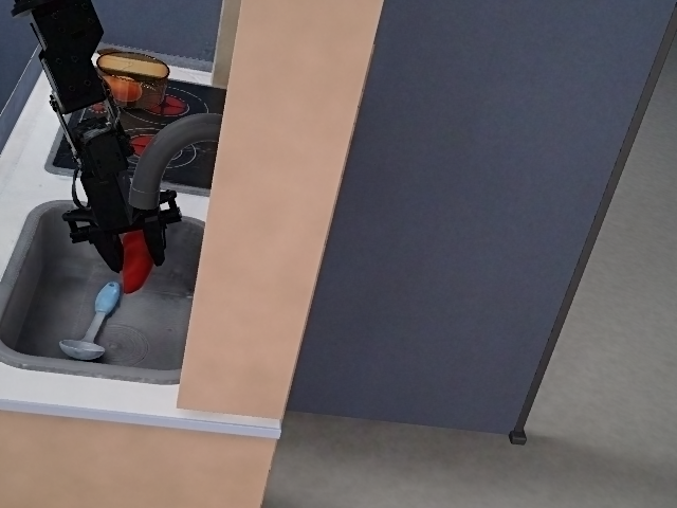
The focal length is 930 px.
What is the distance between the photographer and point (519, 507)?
1.65 metres

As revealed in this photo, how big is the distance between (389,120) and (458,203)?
0.630ft

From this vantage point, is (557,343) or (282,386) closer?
(282,386)

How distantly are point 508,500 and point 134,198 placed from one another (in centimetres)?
114.6

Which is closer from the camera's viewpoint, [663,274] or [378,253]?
[378,253]

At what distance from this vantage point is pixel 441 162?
1497mm

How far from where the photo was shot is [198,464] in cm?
72.6

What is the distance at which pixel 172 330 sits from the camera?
877mm

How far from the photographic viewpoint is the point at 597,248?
2.53 m

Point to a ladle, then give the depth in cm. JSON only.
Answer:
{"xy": [105, 306], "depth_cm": 87.3}

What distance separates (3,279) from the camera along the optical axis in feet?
2.52

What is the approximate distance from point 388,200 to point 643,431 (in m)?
0.80

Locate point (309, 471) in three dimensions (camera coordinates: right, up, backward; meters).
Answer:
(-0.050, -0.376, -1.609)

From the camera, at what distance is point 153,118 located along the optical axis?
1078 millimetres

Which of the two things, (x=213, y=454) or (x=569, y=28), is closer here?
(x=213, y=454)

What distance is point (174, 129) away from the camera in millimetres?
708

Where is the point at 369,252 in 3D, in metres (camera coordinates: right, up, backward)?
(0.053, 0.003, -1.567)

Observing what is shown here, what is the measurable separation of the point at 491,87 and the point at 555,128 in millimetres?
132
